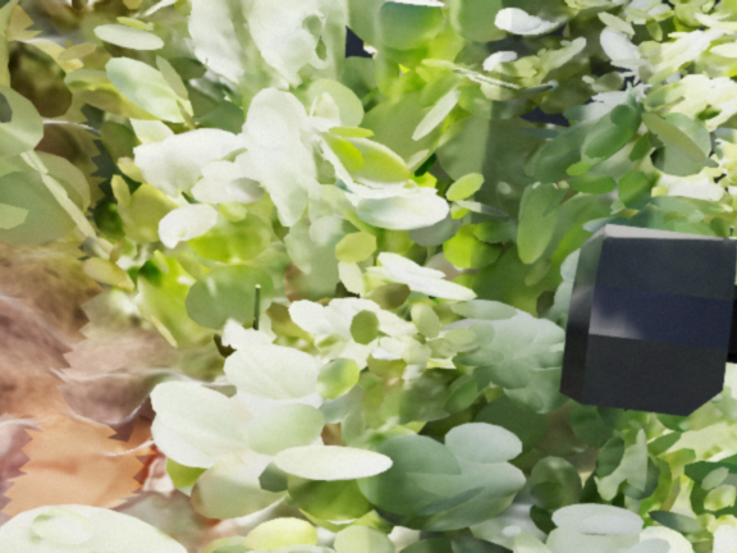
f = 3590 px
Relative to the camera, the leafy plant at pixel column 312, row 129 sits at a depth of 103.4 centimetres.
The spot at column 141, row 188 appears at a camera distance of 114.1 centimetres.
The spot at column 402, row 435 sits 95.7 centimetres from the camera.
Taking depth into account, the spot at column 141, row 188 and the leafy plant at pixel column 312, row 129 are 12.2 centimetres apart.
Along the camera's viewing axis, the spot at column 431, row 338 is 97.7 centimetres out.
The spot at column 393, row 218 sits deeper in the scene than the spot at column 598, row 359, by 19.7 centimetres.
